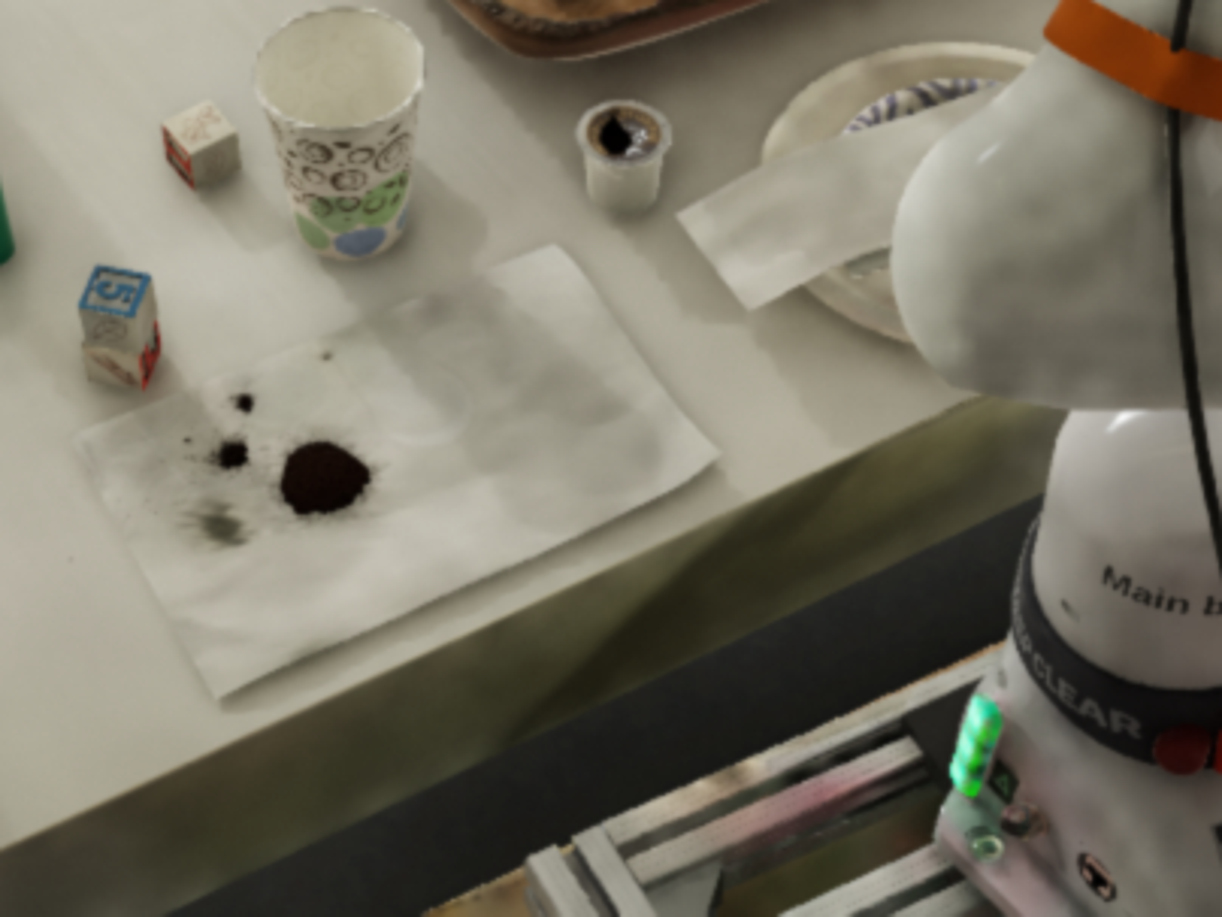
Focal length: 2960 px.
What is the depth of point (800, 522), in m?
1.505
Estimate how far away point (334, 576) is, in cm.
143.2
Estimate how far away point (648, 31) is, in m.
1.613
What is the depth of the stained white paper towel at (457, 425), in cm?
150.5
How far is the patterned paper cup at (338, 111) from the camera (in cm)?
156.2
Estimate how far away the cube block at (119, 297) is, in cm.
149.8
